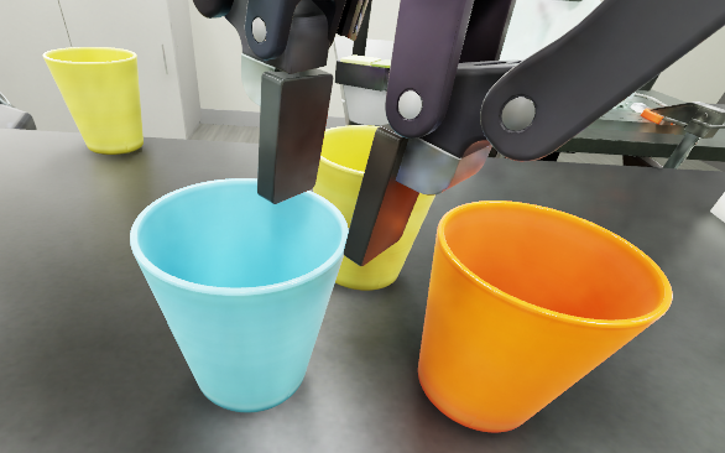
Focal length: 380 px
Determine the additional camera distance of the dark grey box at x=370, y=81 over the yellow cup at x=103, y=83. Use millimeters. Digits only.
304
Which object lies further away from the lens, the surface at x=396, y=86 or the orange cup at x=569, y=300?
orange cup at x=569, y=300
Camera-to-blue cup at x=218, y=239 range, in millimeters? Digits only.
171
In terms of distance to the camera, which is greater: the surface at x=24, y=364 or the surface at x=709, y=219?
surface at x=709, y=219
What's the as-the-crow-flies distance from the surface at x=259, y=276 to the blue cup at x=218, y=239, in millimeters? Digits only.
29
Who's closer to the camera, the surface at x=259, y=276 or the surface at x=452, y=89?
surface at x=452, y=89
